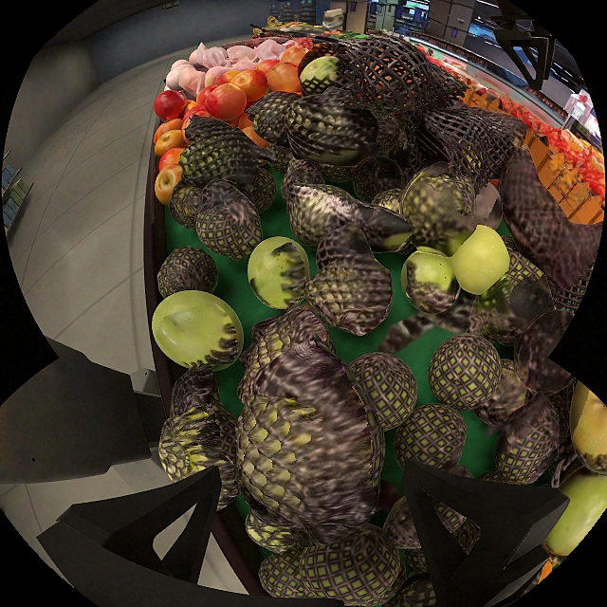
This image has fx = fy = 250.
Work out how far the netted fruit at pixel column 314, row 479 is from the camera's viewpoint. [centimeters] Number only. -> 9
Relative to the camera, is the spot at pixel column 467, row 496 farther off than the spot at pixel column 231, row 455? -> no
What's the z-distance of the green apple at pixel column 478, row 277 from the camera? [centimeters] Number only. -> 19
